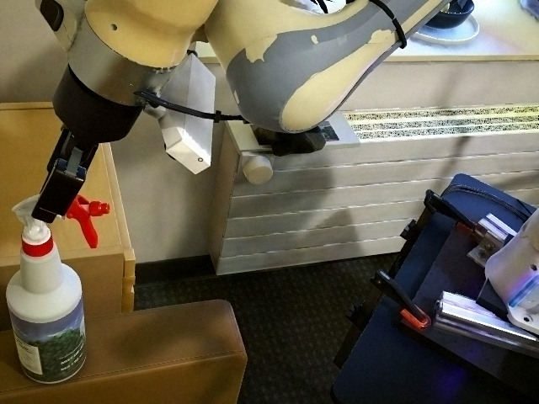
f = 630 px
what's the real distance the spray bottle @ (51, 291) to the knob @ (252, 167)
around 71.8 cm
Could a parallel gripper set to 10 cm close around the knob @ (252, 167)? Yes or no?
yes
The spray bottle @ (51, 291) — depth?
around 72.3 cm
